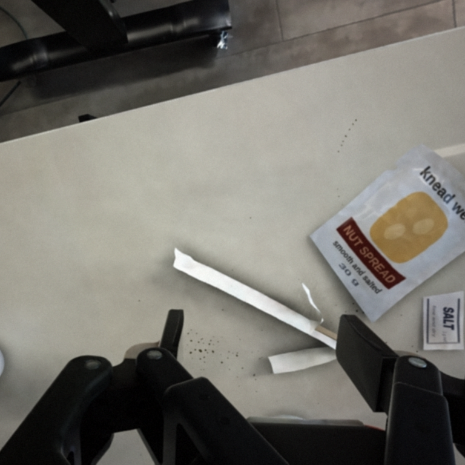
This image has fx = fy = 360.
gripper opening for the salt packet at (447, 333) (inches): 1
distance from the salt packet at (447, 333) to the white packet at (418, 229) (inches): 3
